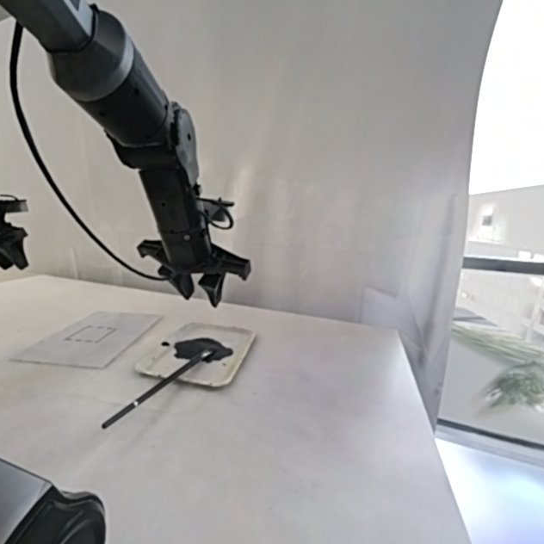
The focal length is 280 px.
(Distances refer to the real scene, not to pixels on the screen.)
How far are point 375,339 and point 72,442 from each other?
2.184 feet

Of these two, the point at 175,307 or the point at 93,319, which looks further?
the point at 175,307

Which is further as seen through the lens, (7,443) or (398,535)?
(7,443)

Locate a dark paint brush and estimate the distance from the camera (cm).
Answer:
(194, 360), 52.8 cm

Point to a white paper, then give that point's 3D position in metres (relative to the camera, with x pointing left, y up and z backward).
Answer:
(99, 339), at (0.427, -0.167, -0.612)

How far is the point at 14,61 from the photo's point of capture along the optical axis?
0.502 feet

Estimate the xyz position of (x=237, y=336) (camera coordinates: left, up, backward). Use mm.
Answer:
(104, -170, -688)

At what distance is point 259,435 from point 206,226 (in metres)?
0.30

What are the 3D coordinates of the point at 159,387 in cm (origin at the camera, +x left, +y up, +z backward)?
(19.1, -19.0, -42.2)

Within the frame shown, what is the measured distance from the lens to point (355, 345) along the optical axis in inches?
27.53

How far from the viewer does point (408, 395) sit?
1.692 ft

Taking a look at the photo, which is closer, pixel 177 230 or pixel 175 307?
pixel 177 230

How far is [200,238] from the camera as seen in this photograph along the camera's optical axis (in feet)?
1.05

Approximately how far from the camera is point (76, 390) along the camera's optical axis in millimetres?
433

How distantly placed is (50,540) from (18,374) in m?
0.55

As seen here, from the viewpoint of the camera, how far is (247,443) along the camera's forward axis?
368 mm

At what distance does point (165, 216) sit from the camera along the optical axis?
28.4cm

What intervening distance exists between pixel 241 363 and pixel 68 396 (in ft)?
1.02

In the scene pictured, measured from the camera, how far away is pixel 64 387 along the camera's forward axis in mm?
436

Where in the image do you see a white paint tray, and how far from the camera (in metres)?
(235, 346), 0.637 metres
